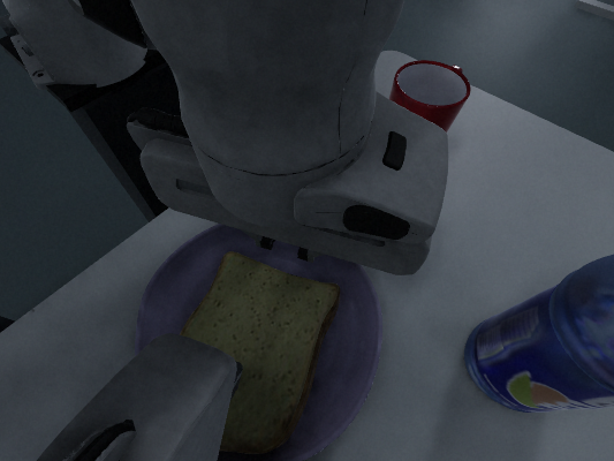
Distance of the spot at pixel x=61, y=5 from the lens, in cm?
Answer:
34.9 cm
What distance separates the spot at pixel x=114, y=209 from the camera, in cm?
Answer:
111.2 cm
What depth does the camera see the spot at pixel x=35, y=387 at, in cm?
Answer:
25.0 cm
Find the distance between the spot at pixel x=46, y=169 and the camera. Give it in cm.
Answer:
118.5 cm
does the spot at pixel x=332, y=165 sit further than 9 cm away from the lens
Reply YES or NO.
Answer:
YES
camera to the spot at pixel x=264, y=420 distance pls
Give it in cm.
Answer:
21.9 cm
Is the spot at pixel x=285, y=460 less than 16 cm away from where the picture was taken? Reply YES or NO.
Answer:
NO
